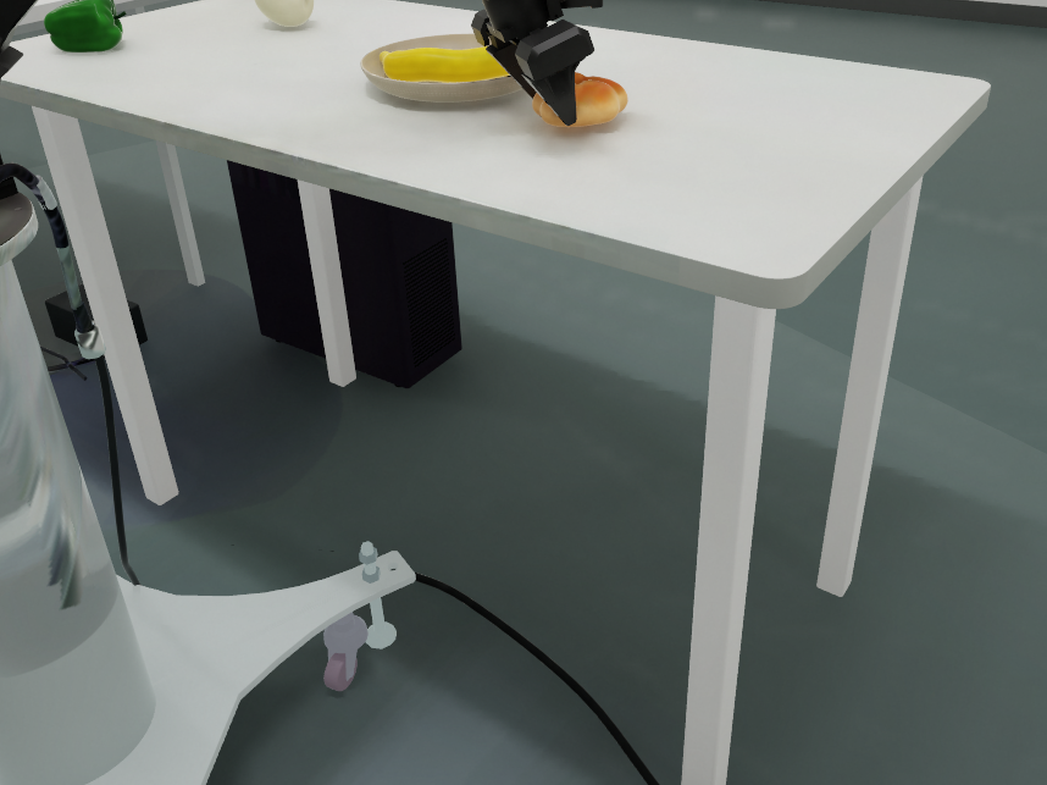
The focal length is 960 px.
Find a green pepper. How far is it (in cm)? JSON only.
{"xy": [75, 27], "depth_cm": 126.1}
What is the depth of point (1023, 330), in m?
2.053
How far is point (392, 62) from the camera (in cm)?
107.7
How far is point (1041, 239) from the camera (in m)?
2.435
